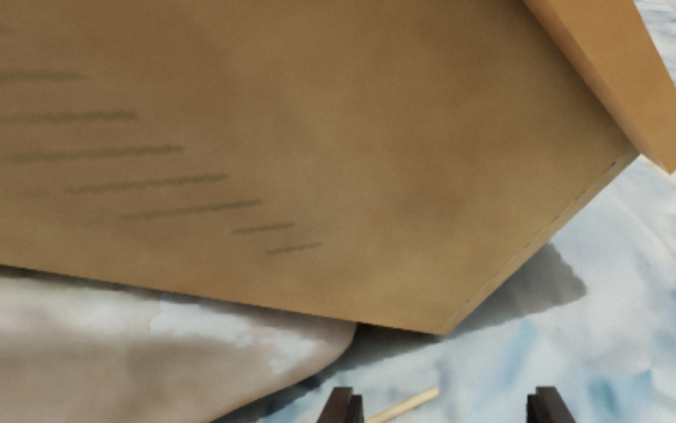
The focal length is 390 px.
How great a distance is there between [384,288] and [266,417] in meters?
0.05

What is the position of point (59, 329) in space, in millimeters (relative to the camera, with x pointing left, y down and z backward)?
(41, 18, -78)

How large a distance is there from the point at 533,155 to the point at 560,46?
25 millimetres

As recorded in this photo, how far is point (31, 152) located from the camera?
6.1cm

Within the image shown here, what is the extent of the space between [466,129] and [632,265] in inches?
4.25

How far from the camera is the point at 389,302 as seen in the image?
103 millimetres

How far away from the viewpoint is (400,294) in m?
0.10

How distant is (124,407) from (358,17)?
0.09 metres

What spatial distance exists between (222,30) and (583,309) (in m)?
0.13

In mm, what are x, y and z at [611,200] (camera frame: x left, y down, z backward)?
(-122, -4, -148)

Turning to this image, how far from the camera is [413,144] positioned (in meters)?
0.07

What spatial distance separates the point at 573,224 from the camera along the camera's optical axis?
14.3 cm

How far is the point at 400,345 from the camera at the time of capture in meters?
0.13

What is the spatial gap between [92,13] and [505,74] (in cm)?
5.8

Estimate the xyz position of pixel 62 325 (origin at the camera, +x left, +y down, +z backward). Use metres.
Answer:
(0.041, 0.017, -0.078)

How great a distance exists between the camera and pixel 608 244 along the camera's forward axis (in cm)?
13.3

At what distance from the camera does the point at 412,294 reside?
10.3 cm

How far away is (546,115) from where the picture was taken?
2.79 inches
